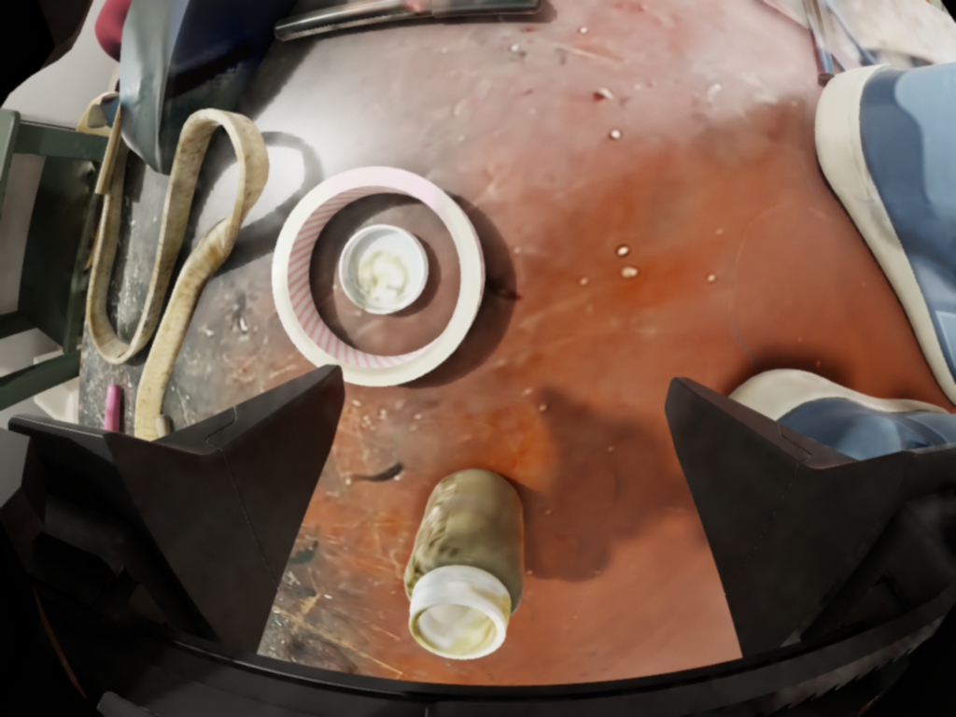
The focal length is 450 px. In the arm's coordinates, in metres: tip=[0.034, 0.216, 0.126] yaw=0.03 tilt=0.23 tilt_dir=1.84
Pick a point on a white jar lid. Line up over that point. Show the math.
White jar lid: at (372, 260)
Spot straight below the gripper: (509, 331)
Offset right in the picture ≈ -0.064 m
Offset up in the picture ≈ 0.031 m
Picture right, in the arm's axes = (cos(yaw), sin(yaw)) = (cos(0.03), sin(0.03)) = (1.000, 0.030)
Picture up, in the arm's axes = (-sin(yaw), cos(yaw)) = (-0.030, 1.000)
Move = offset right × picture right + offset up × picture up = -0.064 × (1.000, 0.030) + 0.031 × (-0.030, 1.000) = (-0.065, 0.029) m
Target = tip + move = (0.034, 0.216) + (-0.065, 0.029) = (-0.031, 0.245) m
Length of the move = √((-0.065)² + 0.029²) = 0.071 m
Lined up already (within 0.02 m)? 0.071 ≥ 0.02, so no
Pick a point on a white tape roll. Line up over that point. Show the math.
White tape roll: at (288, 267)
Spot straight below the gripper: (509, 331)
Offset right in the picture ≈ -0.097 m
Offset up in the picture ≈ 0.029 m
Picture right, in the arm's axes = (cos(yaw), sin(yaw)) = (cos(0.03), sin(0.03)) = (1.000, 0.030)
Picture up, in the arm's axes = (-sin(yaw), cos(yaw)) = (-0.030, 1.000)
Move = offset right × picture right + offset up × picture up = -0.097 × (1.000, 0.030) + 0.029 × (-0.030, 1.000) = (-0.098, 0.026) m
Target = tip + move = (0.034, 0.216) + (-0.098, 0.026) = (-0.064, 0.242) m
Length of the move = √((-0.098)² + 0.026²) = 0.101 m
Lined up already (within 0.02 m)? 0.101 ≥ 0.02, so no
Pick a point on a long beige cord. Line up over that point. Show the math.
Long beige cord: at (159, 358)
Spot straight below the gripper: (509, 331)
Offset right in the picture ≈ -0.197 m
Offset up in the picture ≈ -0.019 m
Picture right, in the arm's axes = (cos(yaw), sin(yaw)) = (cos(0.03), sin(0.03)) = (1.000, 0.030)
Picture up, in the arm's axes = (-sin(yaw), cos(yaw)) = (-0.030, 1.000)
Move = offset right × picture right + offset up × picture up = -0.197 × (1.000, 0.030) + (-0.019) × (-0.030, 1.000) = (-0.196, -0.025) m
Target = tip + move = (0.034, 0.216) + (-0.196, -0.025) = (-0.162, 0.191) m
Length of the move = √((-0.196)² + (-0.025)²) = 0.198 m
Lined up already (within 0.02 m)? 0.198 ≥ 0.02, so no
